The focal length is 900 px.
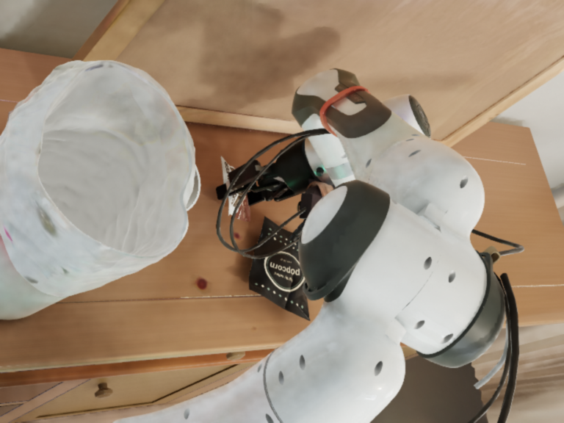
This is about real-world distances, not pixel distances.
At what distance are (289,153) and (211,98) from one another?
0.195 meters

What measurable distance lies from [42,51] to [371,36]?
0.526 metres

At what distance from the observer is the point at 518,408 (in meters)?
2.961

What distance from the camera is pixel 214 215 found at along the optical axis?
1474 millimetres

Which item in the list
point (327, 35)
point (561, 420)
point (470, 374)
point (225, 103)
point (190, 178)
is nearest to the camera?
point (190, 178)

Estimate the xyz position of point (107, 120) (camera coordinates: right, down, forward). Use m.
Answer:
(-0.207, -0.108, 1.069)

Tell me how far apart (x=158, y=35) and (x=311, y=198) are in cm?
31.6

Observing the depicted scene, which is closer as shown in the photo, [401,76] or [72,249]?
[72,249]

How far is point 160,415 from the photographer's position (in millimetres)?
934

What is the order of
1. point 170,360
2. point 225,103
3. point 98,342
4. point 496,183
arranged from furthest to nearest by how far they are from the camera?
point 496,183
point 170,360
point 225,103
point 98,342

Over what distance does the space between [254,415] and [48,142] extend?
45.1 centimetres

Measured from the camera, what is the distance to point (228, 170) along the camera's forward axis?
4.732 feet

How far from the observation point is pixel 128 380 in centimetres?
177.9

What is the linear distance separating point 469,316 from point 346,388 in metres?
0.138

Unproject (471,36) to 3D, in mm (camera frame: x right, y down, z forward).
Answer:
(317, -293, 1506)

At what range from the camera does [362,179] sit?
1.001 m

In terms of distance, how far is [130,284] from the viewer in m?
1.321

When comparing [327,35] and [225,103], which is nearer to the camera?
[327,35]

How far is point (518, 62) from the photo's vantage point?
164.5cm

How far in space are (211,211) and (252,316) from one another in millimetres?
183

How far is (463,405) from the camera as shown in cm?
299.4

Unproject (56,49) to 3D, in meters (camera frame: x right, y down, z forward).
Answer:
(-0.363, -0.260, 1.446)

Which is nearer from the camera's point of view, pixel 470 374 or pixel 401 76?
pixel 401 76
